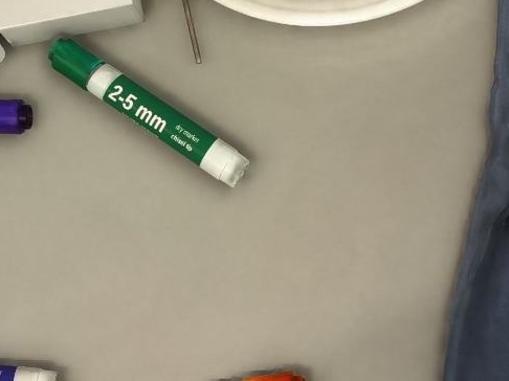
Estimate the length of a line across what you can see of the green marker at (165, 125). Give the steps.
True size ≈ 1.8 cm
Endpoints: (157, 138), (176, 110)
Size in the image = sqrt((176 - 157)^2 + (138 - 110)^2) = 34 px
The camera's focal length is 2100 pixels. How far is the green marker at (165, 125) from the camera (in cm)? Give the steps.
Distance from the camera = focal length * true size / size in the image = 2100 * 1.8 / 34 = 111.2 cm
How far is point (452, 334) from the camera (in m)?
1.032
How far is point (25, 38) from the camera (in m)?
1.123
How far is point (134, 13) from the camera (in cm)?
110.5
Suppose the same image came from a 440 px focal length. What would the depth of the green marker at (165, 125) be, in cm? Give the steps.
Distance from the camera = focal length * true size / size in the image = 440 * 1.8 / 34 = 23.3 cm
